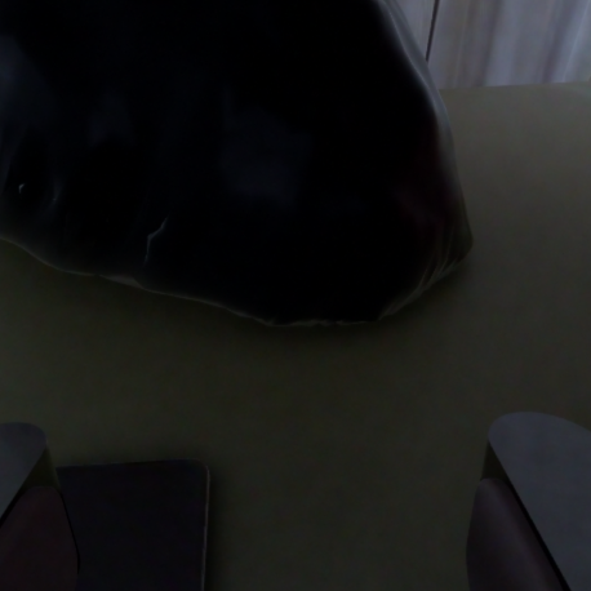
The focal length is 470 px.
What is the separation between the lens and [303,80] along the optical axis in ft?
0.54

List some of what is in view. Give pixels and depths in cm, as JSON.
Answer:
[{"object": "black bin bag", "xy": [75, 137], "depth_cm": 17.4}]

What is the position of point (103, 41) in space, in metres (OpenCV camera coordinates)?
(-0.067, -0.089, 0.161)

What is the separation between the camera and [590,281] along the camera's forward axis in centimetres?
29.3

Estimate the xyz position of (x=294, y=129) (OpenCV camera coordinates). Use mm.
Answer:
(0, -60, 169)

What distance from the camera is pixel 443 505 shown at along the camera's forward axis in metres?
0.17

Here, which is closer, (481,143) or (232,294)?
(232,294)

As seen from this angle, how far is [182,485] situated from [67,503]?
40mm

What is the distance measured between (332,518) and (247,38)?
17.1 centimetres

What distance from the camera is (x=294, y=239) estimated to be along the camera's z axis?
0.631 ft

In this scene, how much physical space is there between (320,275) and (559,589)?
15.5 centimetres

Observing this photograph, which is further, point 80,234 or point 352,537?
point 80,234

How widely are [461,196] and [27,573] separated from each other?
0.26 m

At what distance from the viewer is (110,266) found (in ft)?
0.78

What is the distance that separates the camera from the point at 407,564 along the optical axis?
0.16 metres

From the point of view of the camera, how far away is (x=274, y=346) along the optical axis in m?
0.24

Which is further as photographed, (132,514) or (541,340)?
(541,340)

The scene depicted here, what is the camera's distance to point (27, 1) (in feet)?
0.53
